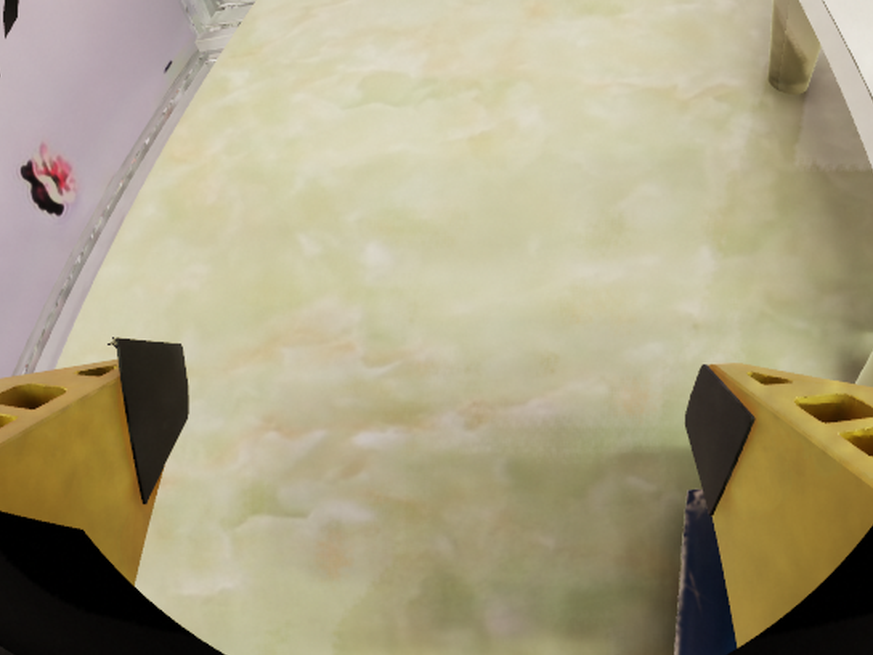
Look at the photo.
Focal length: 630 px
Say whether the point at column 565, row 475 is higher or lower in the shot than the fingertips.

lower

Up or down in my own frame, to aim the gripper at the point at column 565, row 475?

down

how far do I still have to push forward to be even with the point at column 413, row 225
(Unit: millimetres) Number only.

130

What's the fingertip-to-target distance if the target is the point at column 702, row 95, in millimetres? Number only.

206

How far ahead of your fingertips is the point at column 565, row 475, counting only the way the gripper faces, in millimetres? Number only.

39

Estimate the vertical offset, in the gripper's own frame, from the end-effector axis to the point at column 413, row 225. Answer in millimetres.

down by 31

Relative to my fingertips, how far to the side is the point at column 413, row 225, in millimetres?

left by 15

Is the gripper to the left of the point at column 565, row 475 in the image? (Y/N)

Y

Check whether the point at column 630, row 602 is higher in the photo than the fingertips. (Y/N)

N

